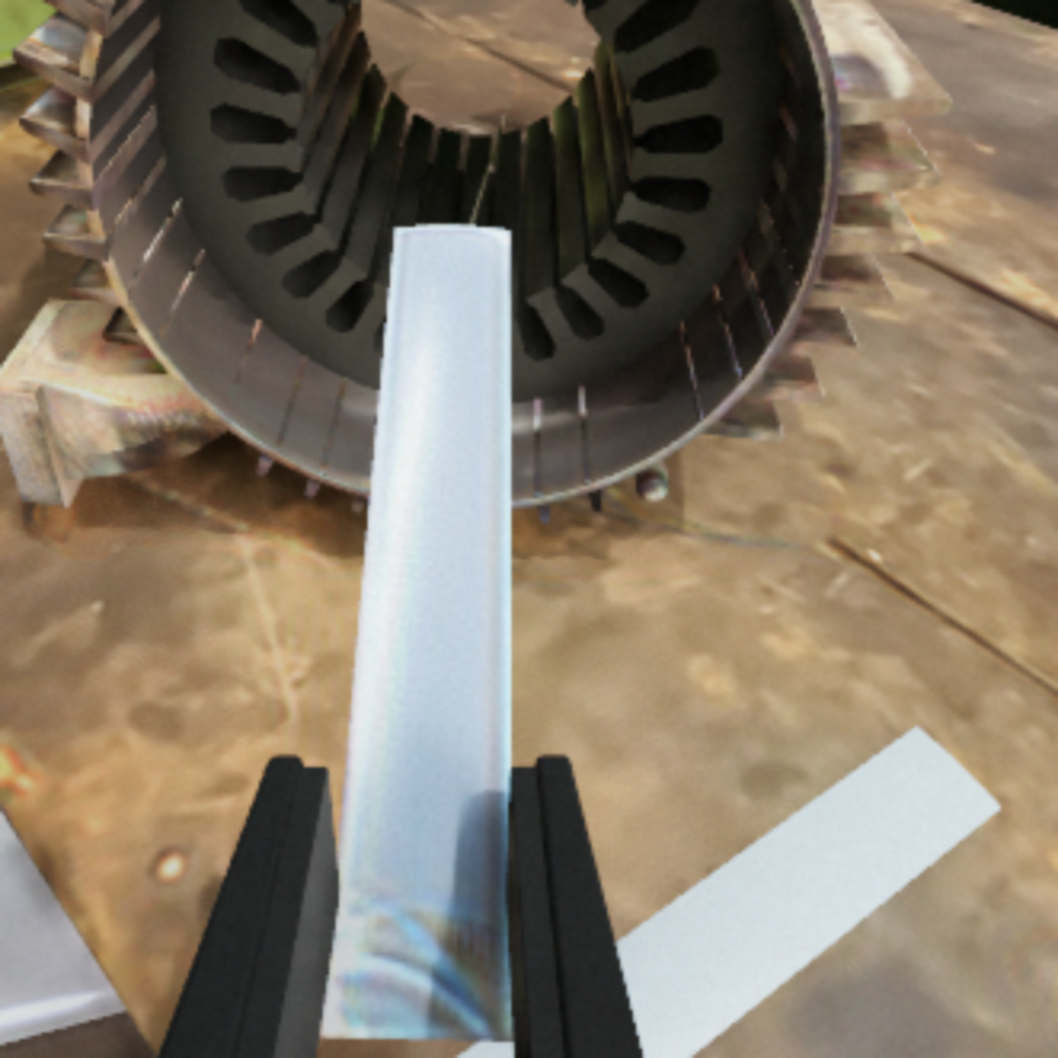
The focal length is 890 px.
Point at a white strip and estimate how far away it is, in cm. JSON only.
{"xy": [426, 596], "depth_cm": 13.7}
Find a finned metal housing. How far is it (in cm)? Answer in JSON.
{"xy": [244, 116], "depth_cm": 20.1}
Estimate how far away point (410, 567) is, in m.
0.14
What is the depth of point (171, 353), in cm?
18.8
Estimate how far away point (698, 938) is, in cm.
17.8
